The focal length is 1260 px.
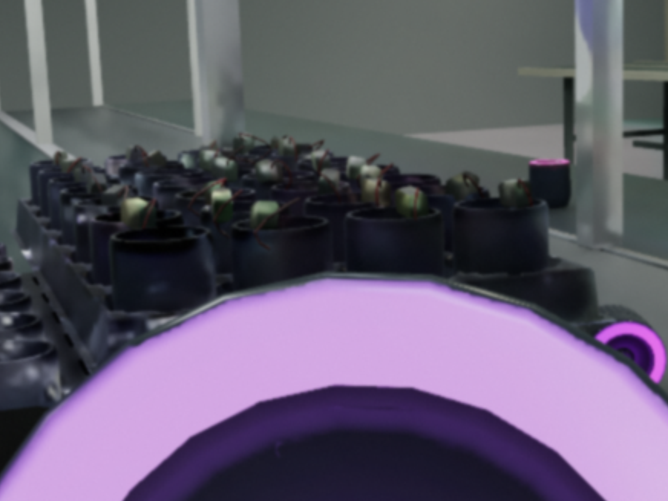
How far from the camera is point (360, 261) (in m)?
0.767

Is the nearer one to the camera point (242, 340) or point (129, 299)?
point (242, 340)

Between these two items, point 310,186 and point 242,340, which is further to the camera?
point 310,186

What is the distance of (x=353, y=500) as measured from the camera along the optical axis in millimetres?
89

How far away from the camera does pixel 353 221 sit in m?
0.769

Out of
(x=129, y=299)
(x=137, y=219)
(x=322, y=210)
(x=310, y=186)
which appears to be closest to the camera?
(x=129, y=299)

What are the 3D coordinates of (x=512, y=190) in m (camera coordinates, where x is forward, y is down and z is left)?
(0.813, -0.039, -0.115)

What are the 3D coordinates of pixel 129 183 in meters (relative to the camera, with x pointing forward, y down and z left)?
(1.144, -0.061, 0.186)

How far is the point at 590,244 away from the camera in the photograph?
4.777 ft

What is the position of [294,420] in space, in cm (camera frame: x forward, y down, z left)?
(8.6, 1.2, 0.3)

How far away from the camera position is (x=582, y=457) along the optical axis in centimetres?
8.2

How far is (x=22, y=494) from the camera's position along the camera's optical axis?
0.083 meters

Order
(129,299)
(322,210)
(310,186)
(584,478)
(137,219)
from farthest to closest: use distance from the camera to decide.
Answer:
1. (310,186)
2. (322,210)
3. (137,219)
4. (129,299)
5. (584,478)

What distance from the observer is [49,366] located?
762mm

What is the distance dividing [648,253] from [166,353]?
1.365 m

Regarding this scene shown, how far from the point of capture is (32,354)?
79.7 centimetres

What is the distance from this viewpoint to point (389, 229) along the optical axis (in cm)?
75.5

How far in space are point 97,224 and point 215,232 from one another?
0.076 m

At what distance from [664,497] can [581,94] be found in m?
1.402

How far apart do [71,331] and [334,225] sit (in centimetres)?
18.6

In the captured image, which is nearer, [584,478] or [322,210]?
[584,478]
